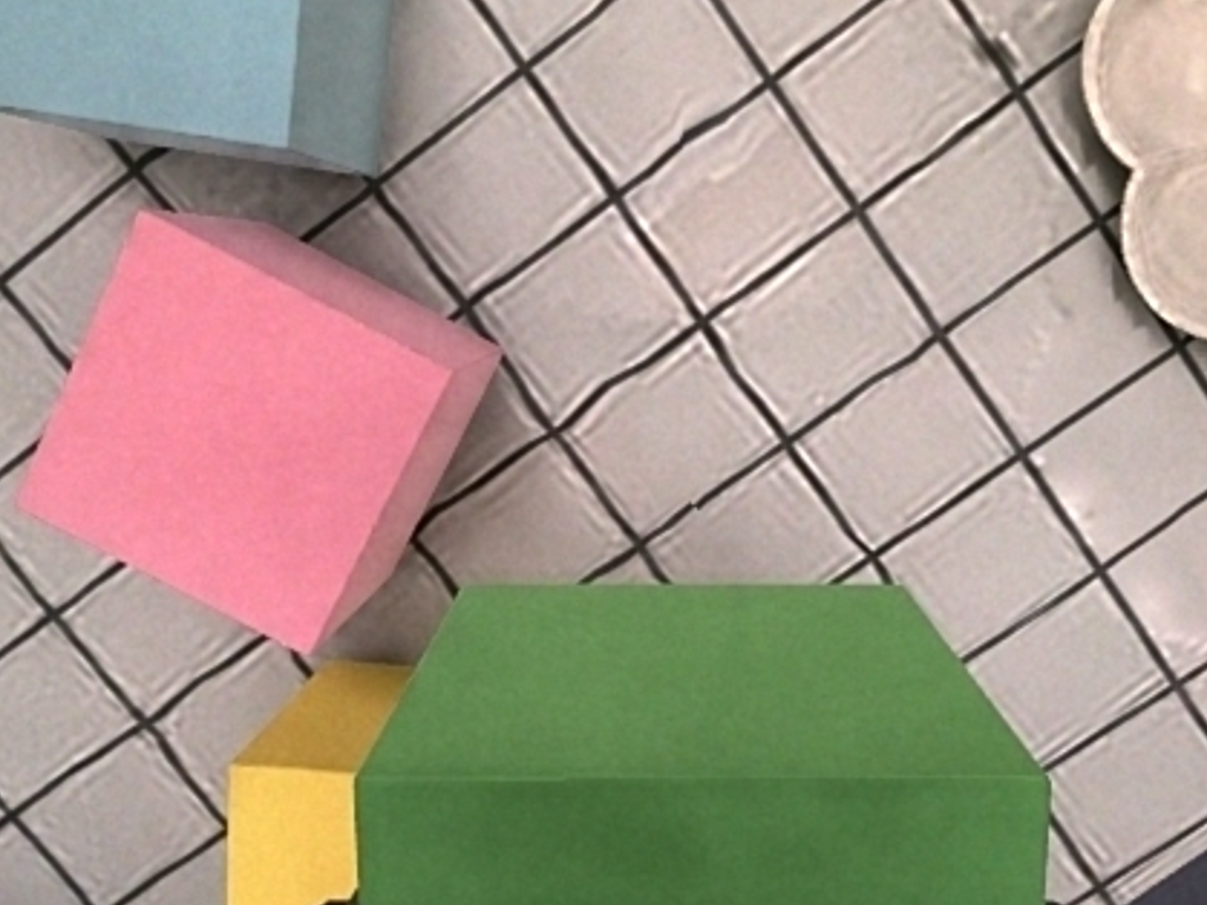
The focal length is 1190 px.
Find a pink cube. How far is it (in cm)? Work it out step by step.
Pixel: (298, 453)
Endpoints: (86, 337), (423, 509)
Span in the image = √((423 - 86)² + (509 - 337)²) = 378 px
Real span ≈ 8.4 cm
Depth = focal length × real span / span in the image = 1190 × 8.4 / 378 = 26.4 cm
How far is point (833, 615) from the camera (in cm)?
16.8
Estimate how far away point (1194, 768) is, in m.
0.32
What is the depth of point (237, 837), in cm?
25.7
